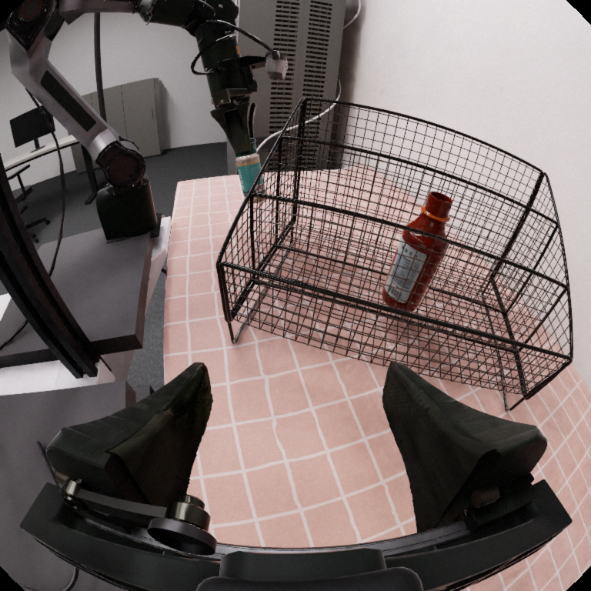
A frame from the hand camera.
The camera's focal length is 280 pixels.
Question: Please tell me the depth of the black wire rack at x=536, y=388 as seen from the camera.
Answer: ~0.205 m

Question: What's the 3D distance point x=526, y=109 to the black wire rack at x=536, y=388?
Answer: ~0.469 m

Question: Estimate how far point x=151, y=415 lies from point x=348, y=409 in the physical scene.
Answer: ~0.231 m

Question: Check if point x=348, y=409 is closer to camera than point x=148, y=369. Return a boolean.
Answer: True

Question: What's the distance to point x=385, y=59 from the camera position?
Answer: ~0.582 m

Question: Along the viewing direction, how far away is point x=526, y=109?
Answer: ~0.289 m

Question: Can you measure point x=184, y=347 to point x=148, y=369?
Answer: ~0.951 m

